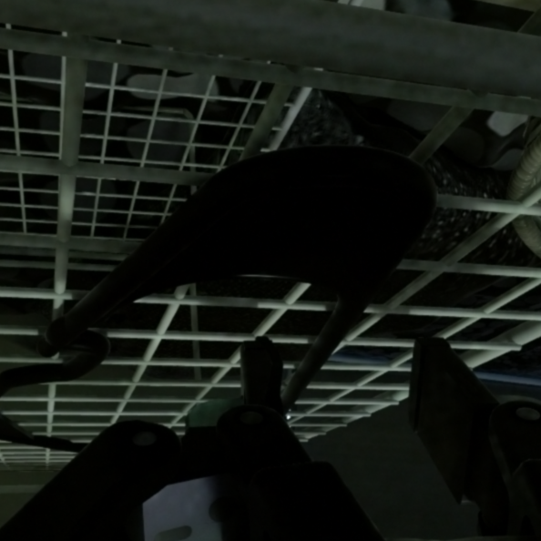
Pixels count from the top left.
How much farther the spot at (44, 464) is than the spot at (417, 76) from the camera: 15.7 in.
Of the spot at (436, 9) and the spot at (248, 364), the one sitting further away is the spot at (436, 9).
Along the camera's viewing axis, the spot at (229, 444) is 4.5 in out.
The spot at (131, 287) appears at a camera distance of 5.2 in.
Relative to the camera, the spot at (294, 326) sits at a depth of 34.3 in.
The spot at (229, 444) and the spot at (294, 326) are 29.8 in apart.
